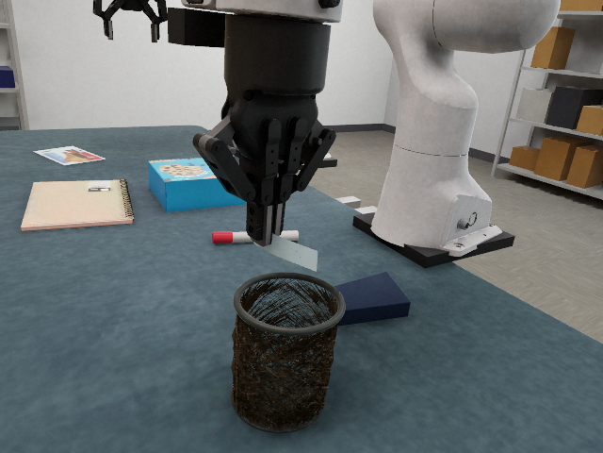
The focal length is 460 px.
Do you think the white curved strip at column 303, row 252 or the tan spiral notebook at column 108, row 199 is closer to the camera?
the white curved strip
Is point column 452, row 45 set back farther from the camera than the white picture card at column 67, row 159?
no
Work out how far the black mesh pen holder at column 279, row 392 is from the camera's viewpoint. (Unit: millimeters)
about 355 mm
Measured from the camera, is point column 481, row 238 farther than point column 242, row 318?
yes
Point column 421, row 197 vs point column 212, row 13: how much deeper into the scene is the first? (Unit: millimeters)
about 323 mm
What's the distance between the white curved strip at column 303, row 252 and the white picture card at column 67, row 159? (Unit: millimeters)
about 851 mm
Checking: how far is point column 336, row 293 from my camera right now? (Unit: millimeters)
about 385 mm
